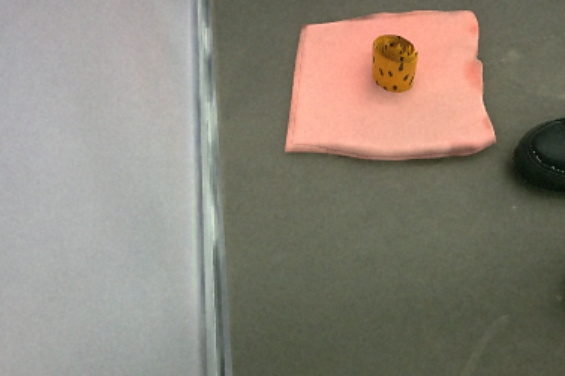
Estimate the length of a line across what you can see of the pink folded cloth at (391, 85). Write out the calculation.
True size ≈ 24.7 cm
Opposite edges: (292, 90), (482, 81)
Size in pixels = √((482 − 292)² + (90 − 81)²) = 190 px
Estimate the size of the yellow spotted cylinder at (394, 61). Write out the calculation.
True size ≈ 6.9 cm
Opposite edges: (394, 34), (394, 92)
Size in pixels = 92 − 34 = 58 px
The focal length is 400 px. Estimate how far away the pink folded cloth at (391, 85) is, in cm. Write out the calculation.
Distance = focal length × true size ÷ size in pixels = 400 × 24.7 ÷ 190 = 52.0 cm
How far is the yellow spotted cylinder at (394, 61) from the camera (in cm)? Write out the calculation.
Distance = focal length × true size ÷ size in pixels = 400 × 6.9 ÷ 58 = 47.6 cm
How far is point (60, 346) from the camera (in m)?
0.23
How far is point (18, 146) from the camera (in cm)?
23.0
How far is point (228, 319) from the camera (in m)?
0.44
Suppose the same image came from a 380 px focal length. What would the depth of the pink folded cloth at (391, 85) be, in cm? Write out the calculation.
Distance = focal length × true size ÷ size in pixels = 380 × 24.7 ÷ 190 = 49.4 cm
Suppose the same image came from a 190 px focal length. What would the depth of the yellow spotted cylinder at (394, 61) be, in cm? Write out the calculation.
Distance = focal length × true size ÷ size in pixels = 190 × 6.9 ÷ 58 = 22.6 cm
